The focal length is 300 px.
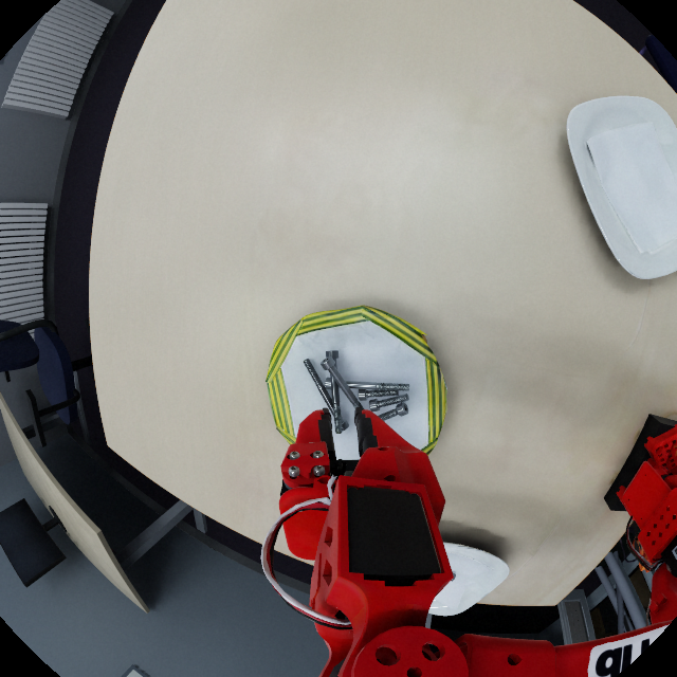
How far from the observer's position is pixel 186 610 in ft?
3.36

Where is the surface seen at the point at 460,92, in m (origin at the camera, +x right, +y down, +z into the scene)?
(0.098, -0.198, 0.171)

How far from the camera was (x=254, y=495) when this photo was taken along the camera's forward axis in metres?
0.32

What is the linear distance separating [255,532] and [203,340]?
266 mm

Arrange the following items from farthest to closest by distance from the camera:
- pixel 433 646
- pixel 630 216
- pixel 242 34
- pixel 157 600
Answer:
pixel 157 600 > pixel 433 646 > pixel 242 34 > pixel 630 216

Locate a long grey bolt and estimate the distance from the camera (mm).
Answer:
[350, 396], 229 mm

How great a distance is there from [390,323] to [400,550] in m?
0.15

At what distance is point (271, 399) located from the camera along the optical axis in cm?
24.5

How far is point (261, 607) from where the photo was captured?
3.905 feet

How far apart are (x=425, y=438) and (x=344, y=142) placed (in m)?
0.24

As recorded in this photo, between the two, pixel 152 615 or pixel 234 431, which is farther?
pixel 152 615

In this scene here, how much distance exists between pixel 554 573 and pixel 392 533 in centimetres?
38.4

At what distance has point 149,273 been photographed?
299 mm

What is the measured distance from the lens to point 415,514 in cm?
7.7

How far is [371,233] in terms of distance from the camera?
0.722 feet

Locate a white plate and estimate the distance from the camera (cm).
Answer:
[479,583], 23.6 cm

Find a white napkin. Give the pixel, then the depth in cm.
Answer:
[640,205], 13.6 cm

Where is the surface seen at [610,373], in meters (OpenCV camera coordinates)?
(0.229, 0.030, 0.179)

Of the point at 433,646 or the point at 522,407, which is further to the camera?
the point at 433,646

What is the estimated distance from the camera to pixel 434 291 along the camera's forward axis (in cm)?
21.5
